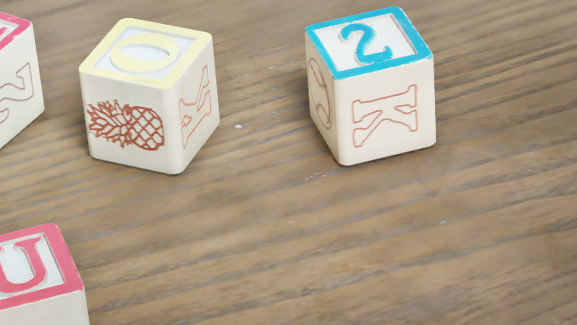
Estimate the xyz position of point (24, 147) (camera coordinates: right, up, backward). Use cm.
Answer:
(-7.6, 0.4, -72.0)

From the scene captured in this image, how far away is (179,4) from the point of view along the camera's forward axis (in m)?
0.778

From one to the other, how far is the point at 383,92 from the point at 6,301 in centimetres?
13.4

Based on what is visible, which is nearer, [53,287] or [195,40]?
[53,287]

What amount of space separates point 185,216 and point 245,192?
0.063ft

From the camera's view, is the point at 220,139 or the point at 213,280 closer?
the point at 213,280

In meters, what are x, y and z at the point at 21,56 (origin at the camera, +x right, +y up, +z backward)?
(-0.077, 0.030, -0.715)

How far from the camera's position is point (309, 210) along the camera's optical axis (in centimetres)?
68.7

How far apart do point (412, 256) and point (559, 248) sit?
0.039 metres

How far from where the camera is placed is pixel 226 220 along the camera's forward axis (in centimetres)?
68.6

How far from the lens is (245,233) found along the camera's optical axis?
2.231ft

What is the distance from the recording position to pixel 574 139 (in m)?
0.706

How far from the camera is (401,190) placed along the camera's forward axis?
0.692m

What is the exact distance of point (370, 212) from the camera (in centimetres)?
68.5

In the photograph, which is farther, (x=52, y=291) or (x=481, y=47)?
(x=481, y=47)

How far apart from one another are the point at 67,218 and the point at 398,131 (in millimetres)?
96

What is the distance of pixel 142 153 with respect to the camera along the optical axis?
2.307 feet
